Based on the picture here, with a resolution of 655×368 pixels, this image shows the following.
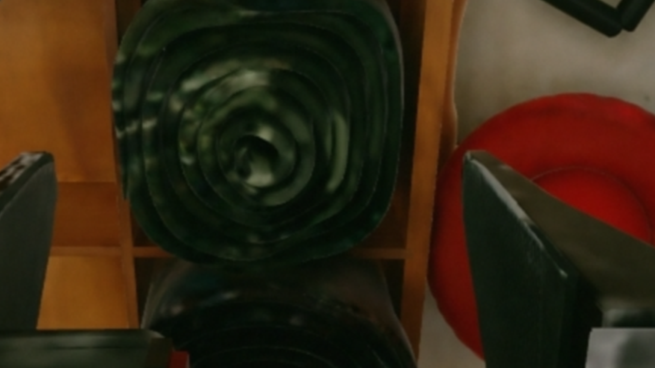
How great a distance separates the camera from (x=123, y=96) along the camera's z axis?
0.726ft

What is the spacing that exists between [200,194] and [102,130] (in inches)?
2.97

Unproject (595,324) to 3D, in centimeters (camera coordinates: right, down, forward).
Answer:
(3.8, 2.0, 13.0)

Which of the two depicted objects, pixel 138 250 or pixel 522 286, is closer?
pixel 522 286

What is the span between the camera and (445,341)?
1.128 feet

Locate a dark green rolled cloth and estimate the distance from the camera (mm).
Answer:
(309, 168), 227 mm

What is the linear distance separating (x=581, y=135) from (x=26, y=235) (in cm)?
16.1

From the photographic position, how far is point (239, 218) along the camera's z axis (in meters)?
0.239

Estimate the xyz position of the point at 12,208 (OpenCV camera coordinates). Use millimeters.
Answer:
(-59, 5, 163)

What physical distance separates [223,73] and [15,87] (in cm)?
10.0

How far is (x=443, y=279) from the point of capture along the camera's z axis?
0.890 ft

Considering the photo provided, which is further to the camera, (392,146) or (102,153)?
(102,153)

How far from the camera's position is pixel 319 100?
231 mm

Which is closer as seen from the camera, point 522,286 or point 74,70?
point 522,286

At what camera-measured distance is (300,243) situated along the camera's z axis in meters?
0.254

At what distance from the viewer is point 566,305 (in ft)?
0.451

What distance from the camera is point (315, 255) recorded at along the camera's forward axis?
24.9 centimetres

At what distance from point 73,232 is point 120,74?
7.1cm
